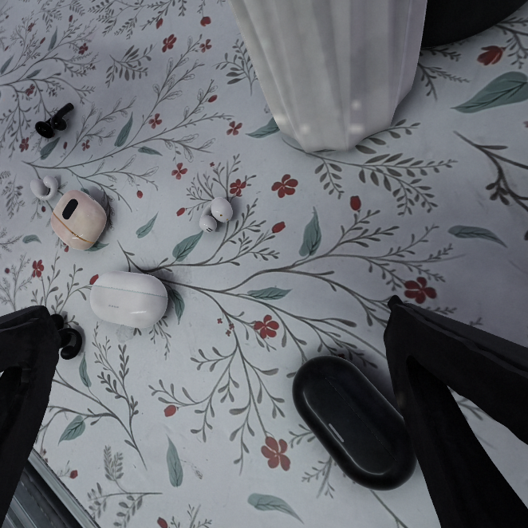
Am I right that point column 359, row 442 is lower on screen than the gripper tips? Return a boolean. True
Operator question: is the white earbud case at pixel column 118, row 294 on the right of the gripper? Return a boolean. False
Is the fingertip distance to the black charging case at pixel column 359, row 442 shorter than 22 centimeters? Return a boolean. True
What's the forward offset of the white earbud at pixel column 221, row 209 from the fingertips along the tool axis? 13.1 centimeters
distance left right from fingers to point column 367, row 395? Right by 6.6 centimeters
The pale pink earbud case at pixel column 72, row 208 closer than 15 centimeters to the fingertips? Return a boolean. False
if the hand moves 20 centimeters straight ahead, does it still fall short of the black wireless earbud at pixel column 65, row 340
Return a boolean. False
